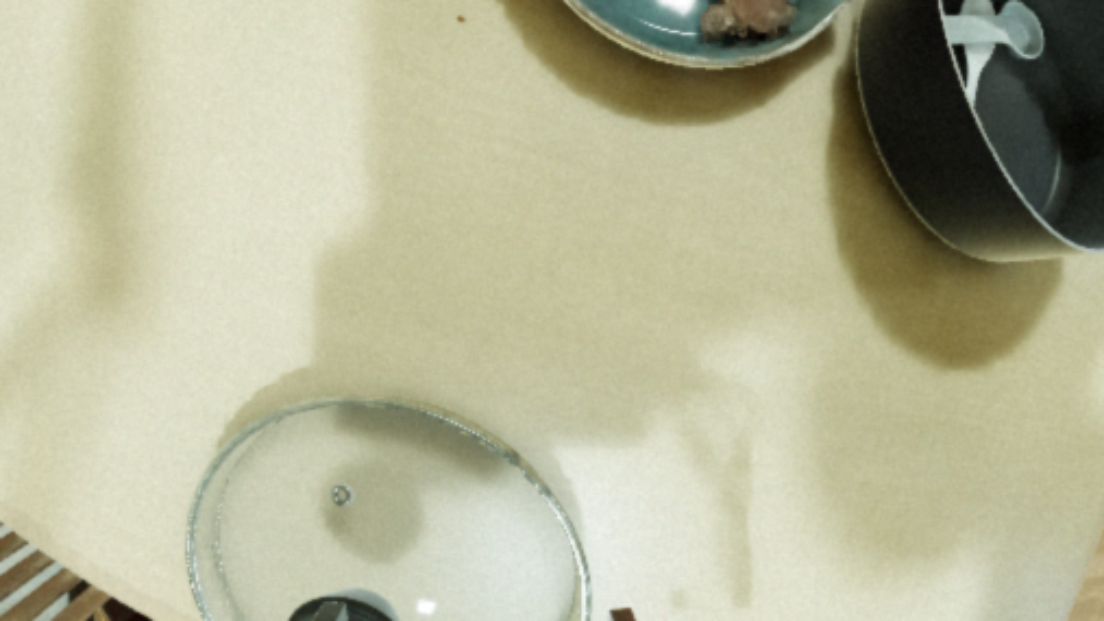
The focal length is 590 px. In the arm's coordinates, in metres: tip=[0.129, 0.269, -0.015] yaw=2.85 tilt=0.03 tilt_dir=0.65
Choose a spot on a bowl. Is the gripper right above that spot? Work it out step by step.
Bowl: pixel (673, 29)
Spot straight below the gripper: (487, 554)
Gap right in the image ≈ 0.093 m
Gap up in the image ≈ 0.249 m
Image right, in the arm's axes = (cos(yaw), sin(yaw)) = (cos(2.85), sin(2.85)) = (-0.958, 0.287)
Image up, in the arm's axes = (-sin(yaw), cos(yaw)) = (-0.287, -0.958)
Move = gap right × image right + gap up × image up = 0.093 × (-0.958, 0.287) + 0.249 × (-0.287, -0.958) = (-0.161, -0.212) m
New position = tip + move = (0.129, 0.269) + (-0.161, -0.212) = (-0.032, 0.057) m
Distance to move = √((-0.161)² + (-0.212)²) = 0.266 m
Lined up (within 0.02 m)? 0.266 ≥ 0.02, so no
